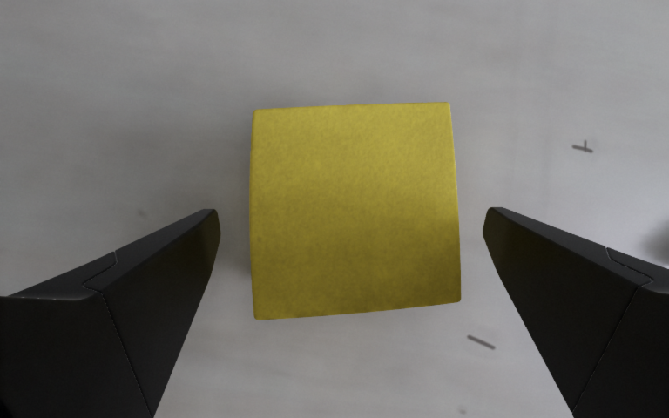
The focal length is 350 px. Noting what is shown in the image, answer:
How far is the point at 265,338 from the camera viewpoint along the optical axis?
155 mm

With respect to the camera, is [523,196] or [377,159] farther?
[523,196]

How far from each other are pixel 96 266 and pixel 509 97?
0.177 metres

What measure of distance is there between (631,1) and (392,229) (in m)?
0.188

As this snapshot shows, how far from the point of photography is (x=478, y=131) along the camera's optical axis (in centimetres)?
16.6

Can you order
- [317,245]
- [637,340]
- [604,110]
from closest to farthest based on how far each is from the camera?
1. [637,340]
2. [317,245]
3. [604,110]

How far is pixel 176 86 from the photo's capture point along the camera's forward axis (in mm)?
154

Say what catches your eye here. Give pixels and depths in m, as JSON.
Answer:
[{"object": "yellow cube", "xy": [361, 228], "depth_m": 0.100}]

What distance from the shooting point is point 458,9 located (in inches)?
6.57

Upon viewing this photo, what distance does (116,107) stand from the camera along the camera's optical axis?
5.98 inches

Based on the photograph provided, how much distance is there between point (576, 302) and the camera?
0.077 m

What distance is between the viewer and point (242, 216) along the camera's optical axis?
155 mm

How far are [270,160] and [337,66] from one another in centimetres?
8.3

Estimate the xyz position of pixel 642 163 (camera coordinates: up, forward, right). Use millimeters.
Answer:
(23, 173, 153)

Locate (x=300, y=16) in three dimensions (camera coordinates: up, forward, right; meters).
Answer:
(0.088, 0.160, -0.015)

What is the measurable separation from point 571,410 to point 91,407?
10.0 cm

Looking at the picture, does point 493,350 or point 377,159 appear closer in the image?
point 377,159

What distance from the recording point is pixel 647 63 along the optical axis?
0.175 meters
